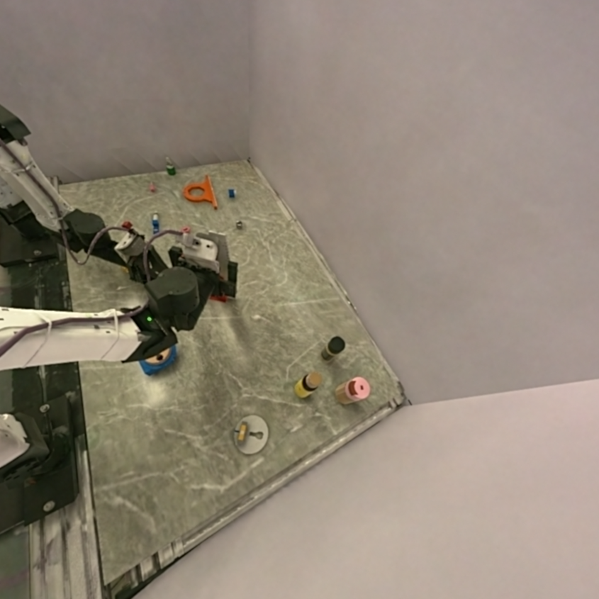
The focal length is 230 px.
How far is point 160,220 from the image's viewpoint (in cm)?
78.5

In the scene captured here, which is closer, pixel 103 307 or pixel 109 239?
pixel 109 239

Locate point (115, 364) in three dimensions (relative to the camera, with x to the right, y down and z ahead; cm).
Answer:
(-44.9, 16.0, 54.1)

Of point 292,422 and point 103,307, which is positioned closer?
point 292,422

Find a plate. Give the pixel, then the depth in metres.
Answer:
(246, 422), 0.512 metres

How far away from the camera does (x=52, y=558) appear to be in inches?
14.80

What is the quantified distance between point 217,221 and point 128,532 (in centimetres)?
83.2

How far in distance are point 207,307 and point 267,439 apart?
38.5 cm

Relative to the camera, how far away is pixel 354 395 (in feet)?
1.661

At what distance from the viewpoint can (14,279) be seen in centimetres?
59.1

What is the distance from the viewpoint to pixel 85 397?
49.7 cm

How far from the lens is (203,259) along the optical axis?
0.408 meters

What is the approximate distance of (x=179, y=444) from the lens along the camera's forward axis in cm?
48.8

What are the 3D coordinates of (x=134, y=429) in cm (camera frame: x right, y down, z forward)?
(-36.4, 28.5, 48.6)

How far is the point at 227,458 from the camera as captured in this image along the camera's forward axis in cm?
49.1

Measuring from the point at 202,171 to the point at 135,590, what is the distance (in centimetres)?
120.3

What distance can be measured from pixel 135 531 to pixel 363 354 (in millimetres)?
623

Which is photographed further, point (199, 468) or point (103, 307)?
point (103, 307)
